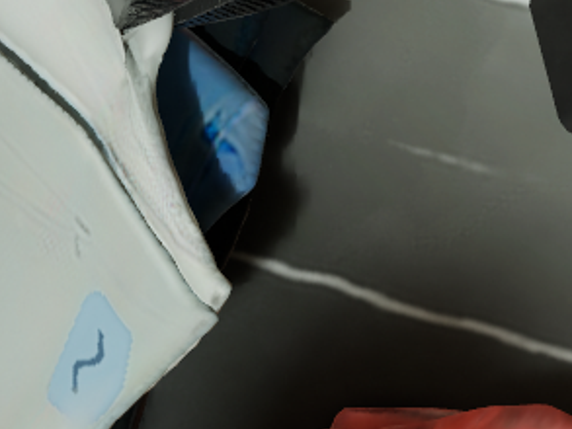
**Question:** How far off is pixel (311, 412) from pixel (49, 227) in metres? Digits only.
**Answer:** 0.127

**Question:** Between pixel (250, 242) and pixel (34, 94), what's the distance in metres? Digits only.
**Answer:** 0.116

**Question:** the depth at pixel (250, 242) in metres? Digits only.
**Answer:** 1.080

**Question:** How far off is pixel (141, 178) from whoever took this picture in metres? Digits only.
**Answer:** 0.981

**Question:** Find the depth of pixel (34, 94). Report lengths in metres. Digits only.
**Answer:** 1.006

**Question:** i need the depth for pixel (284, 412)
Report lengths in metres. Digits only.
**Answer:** 1.061

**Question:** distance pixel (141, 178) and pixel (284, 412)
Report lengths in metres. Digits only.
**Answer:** 0.124

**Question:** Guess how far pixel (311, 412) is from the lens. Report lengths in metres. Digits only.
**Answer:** 1.058

